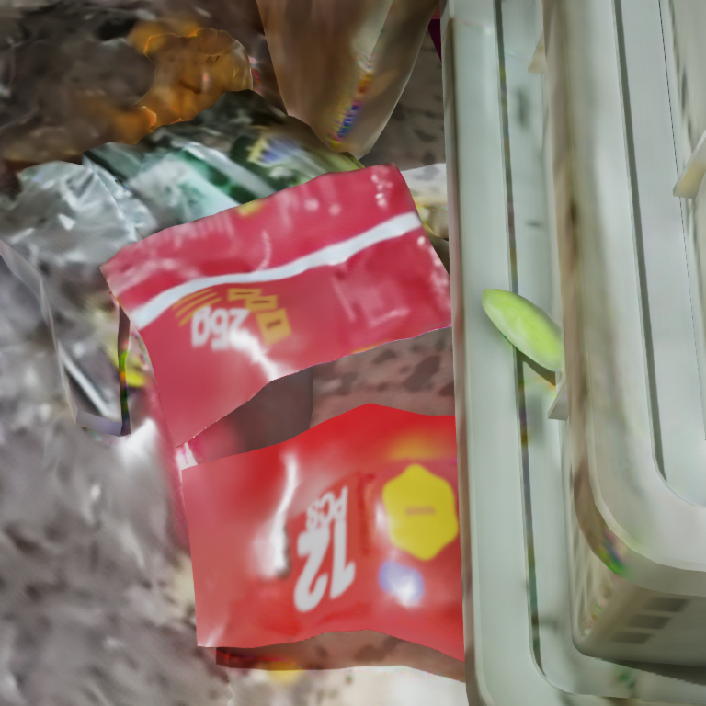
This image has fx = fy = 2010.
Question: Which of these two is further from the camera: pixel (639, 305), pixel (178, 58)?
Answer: pixel (178, 58)

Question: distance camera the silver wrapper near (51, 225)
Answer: ~1026 mm

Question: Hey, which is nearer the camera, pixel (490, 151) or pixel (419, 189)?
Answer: pixel (490, 151)

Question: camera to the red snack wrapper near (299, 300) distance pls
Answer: ~961 mm

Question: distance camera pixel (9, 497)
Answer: ~962 mm

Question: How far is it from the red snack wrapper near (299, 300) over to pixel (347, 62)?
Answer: ~146 mm

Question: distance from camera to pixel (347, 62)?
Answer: ~1033 mm

